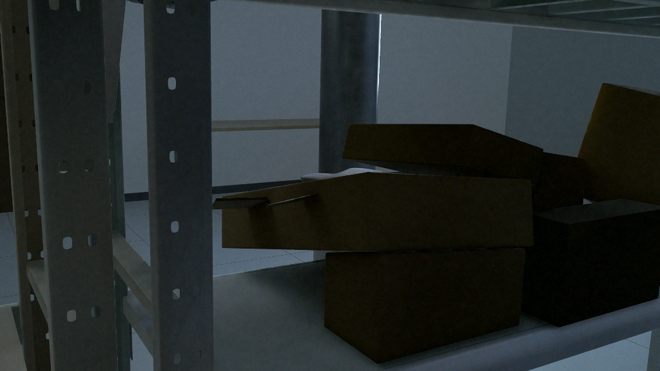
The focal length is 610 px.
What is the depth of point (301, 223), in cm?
79.0
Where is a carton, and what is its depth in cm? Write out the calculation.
Location: (450, 293)
Opposite edges: (324, 308), (521, 303)
Size in pixels = √((521 − 324)² + (308 − 303)²) = 197 px
Physical size ≈ 25.6 cm
Depth = focal length × physical size / size in pixels = 610 × 25.6 / 197 = 79.3 cm
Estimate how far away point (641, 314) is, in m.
0.911
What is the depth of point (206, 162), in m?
0.524
